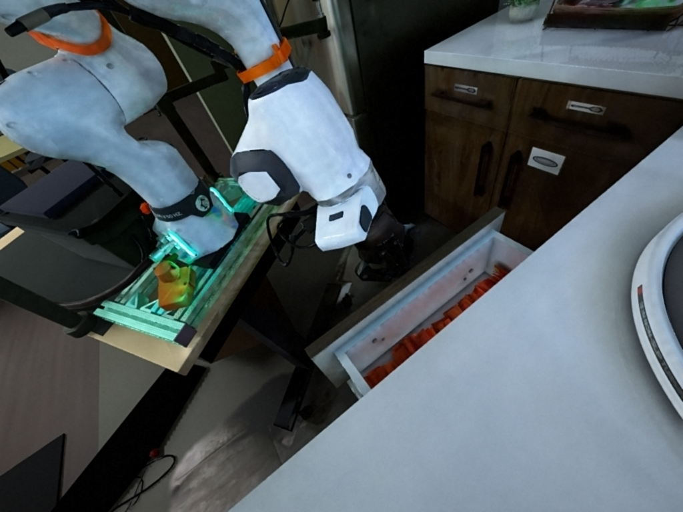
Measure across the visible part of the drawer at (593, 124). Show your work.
Real size ≈ 15.7 cm
Edge pixels: (590, 154), (599, 88)
Apparent size = √((599 - 590)² + (154 - 88)²) = 67 px
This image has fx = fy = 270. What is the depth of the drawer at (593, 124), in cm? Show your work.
Distance from the camera = focal length · real size / apparent size = 270 · 15.7 / 67 = 63.3 cm
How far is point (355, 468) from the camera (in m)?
0.261
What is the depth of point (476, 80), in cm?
85.2
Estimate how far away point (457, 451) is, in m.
0.252
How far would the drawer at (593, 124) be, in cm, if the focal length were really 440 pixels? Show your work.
Distance from the camera = focal length · real size / apparent size = 440 · 15.7 / 67 = 103.1 cm
